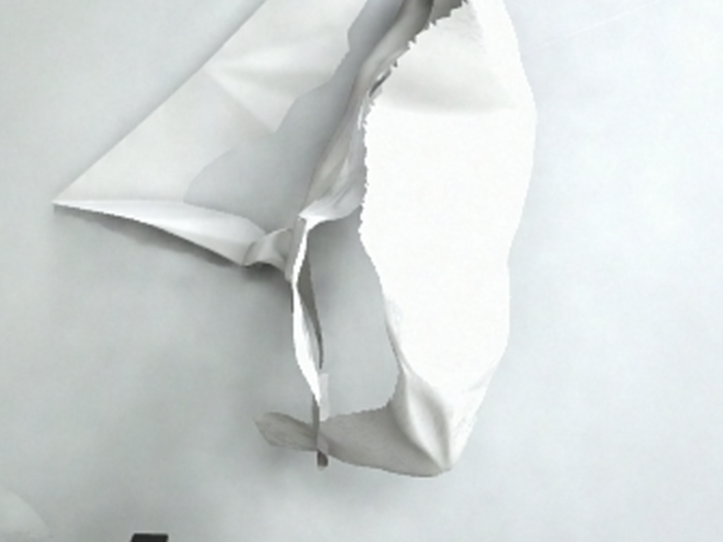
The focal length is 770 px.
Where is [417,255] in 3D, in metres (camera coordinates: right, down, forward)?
(0.014, -0.003, 0.214)

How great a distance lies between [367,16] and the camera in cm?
29.7

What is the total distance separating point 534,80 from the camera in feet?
0.963

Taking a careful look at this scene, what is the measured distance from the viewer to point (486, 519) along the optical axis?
302 millimetres

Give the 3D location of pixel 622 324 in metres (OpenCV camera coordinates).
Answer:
(0.092, 0.021, 0.295)

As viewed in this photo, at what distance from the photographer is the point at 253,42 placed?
0.293m

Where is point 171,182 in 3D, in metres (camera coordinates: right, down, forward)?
(-0.076, -0.034, 0.304)

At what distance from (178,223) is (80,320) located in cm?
6.3

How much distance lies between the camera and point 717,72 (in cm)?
28.9

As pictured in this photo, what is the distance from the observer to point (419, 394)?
21.1 cm

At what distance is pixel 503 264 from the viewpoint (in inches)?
8.87

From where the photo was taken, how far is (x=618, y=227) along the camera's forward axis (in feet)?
0.964

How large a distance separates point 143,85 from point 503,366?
176 millimetres

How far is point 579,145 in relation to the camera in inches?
11.55
